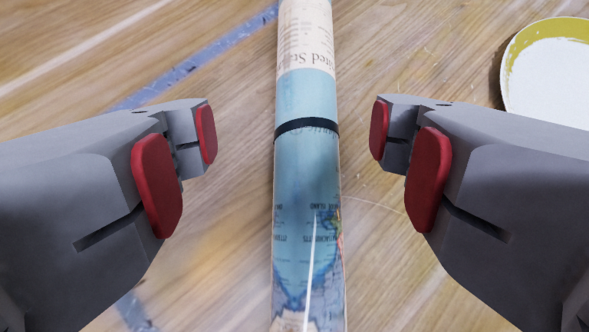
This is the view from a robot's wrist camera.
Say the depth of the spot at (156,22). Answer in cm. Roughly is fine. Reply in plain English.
The distance from the camera to the spot at (156,22) is 27 cm.

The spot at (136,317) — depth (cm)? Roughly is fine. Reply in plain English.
The spot at (136,317) appears at a camera distance of 20 cm.

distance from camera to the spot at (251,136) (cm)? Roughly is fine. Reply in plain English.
The z-distance from the camera to the spot at (251,136) is 25 cm.

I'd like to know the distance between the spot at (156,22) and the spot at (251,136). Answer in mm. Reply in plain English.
The segment joining the spot at (156,22) and the spot at (251,136) has a length of 193 mm.

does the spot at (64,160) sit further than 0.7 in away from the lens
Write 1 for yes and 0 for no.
1

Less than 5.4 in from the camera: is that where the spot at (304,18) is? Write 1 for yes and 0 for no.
0

